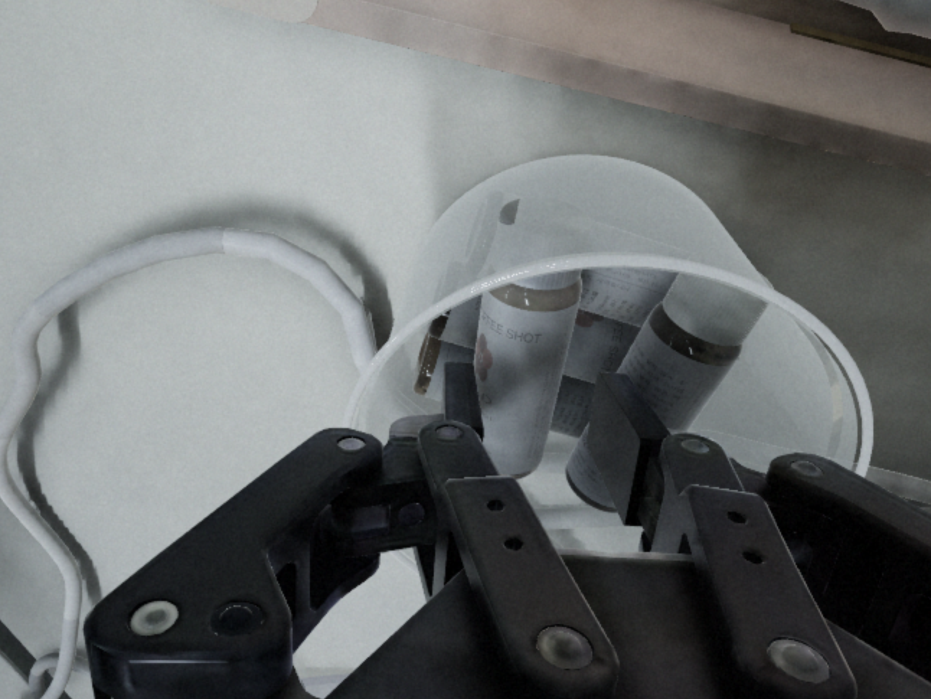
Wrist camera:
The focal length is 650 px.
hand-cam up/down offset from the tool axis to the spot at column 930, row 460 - down 4.6 cm
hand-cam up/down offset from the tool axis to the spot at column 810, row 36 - up 8.7 cm
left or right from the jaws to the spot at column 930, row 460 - right
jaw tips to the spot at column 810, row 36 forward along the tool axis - 1.4 cm
